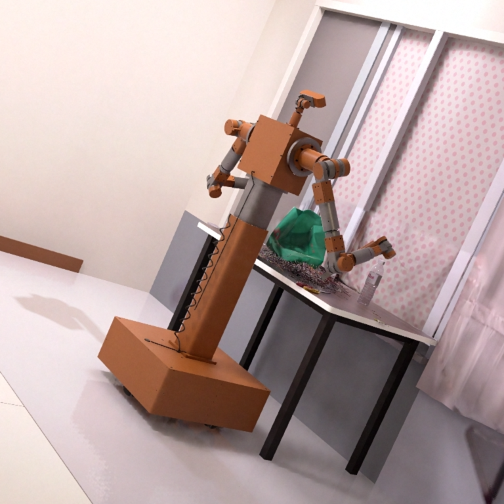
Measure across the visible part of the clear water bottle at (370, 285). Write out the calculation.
Physical size: about 20.8 cm
Opposite edges: (362, 304), (380, 263)
Size in the image = sqrt((380 - 362)^2 + (304 - 263)^2) = 45 px
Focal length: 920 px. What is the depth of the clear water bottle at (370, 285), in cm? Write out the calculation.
Distance from the camera = focal length * physical size / size in the image = 920 * 20.8 / 45 = 425.2 cm
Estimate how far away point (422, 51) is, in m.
4.962
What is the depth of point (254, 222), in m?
3.992
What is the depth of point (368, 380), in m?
4.542
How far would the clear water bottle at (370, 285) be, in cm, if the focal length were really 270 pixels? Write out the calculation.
Distance from the camera = focal length * physical size / size in the image = 270 * 20.8 / 45 = 124.8 cm
